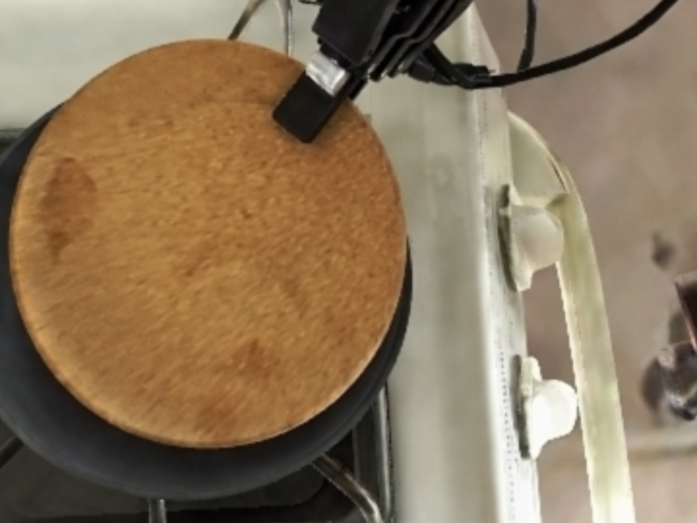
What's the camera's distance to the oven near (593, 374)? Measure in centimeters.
172
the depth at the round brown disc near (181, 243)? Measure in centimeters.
150
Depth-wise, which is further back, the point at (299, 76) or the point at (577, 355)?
point at (577, 355)
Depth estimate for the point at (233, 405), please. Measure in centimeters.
149
